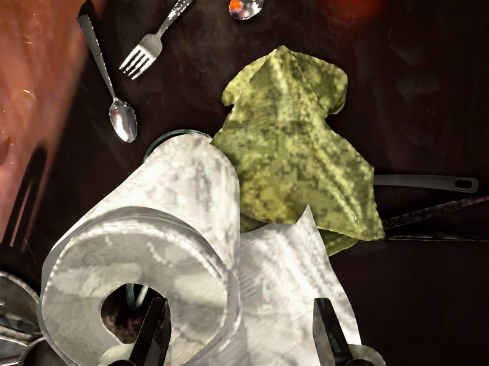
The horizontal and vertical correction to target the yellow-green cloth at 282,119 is 46 mm to the right and 51 mm up.
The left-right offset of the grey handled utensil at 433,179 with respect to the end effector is 273 mm to the right.
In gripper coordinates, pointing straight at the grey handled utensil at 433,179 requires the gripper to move down.
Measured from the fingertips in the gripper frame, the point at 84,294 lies 97 mm to the left, 23 mm down and 38 mm forward.
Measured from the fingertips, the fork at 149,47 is 371 mm away.
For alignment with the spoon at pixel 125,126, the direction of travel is left.
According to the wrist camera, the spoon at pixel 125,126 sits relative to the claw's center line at 33 mm up.
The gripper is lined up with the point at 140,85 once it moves 135 mm to the left and 86 mm up.
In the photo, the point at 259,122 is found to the right of the gripper.
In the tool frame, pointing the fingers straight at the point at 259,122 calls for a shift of 19 mm to the right and 45 mm up.
